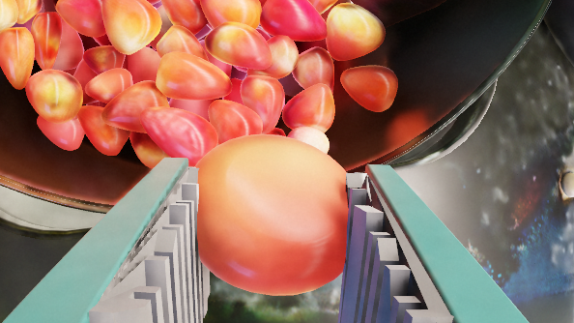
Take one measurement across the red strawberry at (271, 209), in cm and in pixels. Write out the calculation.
True span ≈ 2.4 cm
Edges: (270, 134), (274, 295)
Span in the image = √((274 - 270)² + (295 - 134)²) = 161 px
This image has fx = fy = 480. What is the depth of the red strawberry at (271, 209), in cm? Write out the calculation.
Depth = focal length × true span / span in the image = 480 × 2.4 / 161 = 7.2 cm
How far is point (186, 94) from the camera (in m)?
0.186
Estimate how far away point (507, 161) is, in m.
0.236
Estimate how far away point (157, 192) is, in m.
0.060
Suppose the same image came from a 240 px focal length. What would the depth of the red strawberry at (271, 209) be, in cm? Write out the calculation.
Depth = focal length × true span / span in the image = 240 × 2.4 / 161 = 3.6 cm
